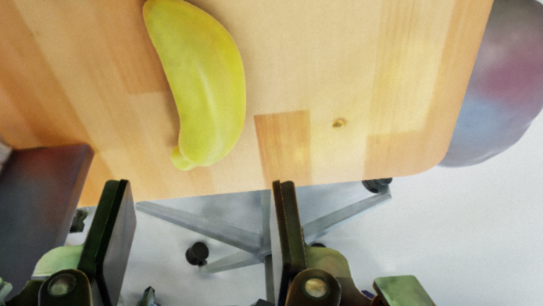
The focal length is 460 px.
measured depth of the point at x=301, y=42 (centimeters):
20.7
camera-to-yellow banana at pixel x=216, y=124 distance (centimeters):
19.5
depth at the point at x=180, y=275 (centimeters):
163.1
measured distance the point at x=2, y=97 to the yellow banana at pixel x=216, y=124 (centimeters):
11.4
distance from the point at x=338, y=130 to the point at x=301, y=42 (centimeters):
6.2
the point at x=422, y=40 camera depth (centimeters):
21.1
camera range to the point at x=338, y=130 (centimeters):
25.2
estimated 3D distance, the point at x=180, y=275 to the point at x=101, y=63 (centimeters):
152.6
